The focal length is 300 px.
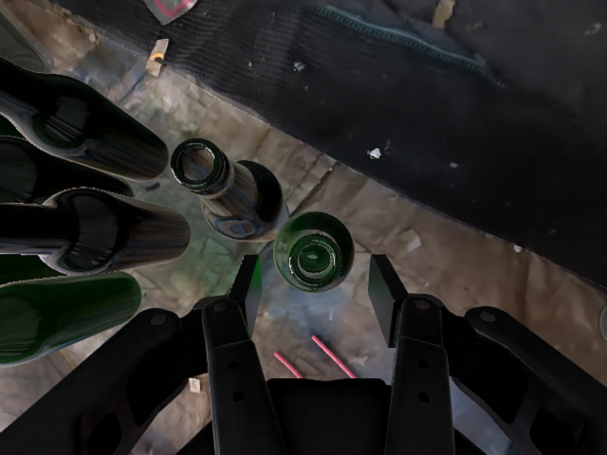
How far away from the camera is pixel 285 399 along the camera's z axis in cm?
7.0

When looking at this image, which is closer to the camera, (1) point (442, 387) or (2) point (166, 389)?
(1) point (442, 387)

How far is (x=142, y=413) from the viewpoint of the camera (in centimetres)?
8.9

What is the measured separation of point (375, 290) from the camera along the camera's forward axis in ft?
0.440

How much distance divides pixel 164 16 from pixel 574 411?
530mm

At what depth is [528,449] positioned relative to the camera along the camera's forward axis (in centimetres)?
7.9

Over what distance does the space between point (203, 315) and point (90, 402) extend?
1.33 inches

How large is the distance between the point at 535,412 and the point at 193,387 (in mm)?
405

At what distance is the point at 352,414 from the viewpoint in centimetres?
6.7

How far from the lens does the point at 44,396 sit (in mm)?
68

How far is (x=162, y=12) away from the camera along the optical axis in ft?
1.338

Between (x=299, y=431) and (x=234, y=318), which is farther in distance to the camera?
(x=234, y=318)

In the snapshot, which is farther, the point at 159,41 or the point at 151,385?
the point at 159,41

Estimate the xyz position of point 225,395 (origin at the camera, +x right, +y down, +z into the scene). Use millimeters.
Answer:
(-16, 35, 63)

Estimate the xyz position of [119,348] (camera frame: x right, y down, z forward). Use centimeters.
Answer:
(-4.9, 3.2, 8.1)

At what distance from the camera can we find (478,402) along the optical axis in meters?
0.094

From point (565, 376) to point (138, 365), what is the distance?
10.7 centimetres
